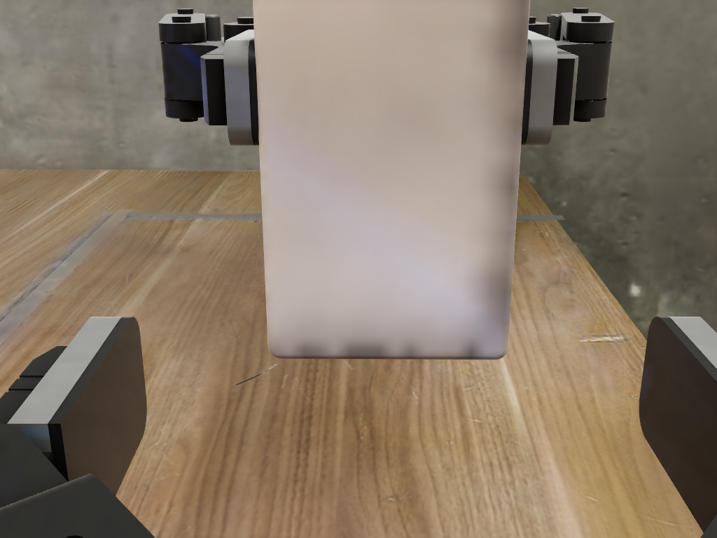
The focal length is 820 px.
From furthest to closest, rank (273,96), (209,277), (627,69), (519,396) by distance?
(627,69) > (209,277) > (519,396) > (273,96)

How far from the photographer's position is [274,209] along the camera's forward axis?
178 mm

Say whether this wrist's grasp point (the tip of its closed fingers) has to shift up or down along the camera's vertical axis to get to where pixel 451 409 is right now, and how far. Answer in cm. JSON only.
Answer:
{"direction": "down", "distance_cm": 6.9}

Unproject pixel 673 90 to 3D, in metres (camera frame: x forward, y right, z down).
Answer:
(1.063, 0.406, -0.230)

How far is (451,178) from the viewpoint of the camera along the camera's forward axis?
0.574 feet

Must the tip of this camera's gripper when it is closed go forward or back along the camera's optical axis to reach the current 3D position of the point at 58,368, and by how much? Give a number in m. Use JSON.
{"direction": "back", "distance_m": 0.030}

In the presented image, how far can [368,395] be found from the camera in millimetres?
508

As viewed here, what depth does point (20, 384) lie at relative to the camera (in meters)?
0.120

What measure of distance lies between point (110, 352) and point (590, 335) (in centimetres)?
51.5

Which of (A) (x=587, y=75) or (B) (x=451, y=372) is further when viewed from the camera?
(B) (x=451, y=372)

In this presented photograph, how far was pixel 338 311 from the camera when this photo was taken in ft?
0.608

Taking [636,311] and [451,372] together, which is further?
[636,311]

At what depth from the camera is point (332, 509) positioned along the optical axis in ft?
1.309

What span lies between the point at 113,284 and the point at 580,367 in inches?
15.15

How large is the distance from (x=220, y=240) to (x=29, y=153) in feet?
1.491

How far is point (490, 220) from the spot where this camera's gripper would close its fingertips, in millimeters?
47

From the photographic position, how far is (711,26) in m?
1.036

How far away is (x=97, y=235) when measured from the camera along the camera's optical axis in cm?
82.4

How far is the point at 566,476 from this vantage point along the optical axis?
1.397 ft

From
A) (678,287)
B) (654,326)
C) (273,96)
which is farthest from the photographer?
(678,287)

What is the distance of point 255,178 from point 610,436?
69.0 centimetres

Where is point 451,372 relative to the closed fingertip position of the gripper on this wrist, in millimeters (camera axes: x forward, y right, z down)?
(393, 55, 53)

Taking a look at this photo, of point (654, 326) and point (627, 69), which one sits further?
point (627, 69)

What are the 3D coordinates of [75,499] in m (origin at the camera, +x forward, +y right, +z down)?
(0.077, -0.026, 0.021)

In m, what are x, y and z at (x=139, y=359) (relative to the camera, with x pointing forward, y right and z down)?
(0.138, -0.037, 0.015)

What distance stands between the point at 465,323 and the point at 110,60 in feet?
3.256

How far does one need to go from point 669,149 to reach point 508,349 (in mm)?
636
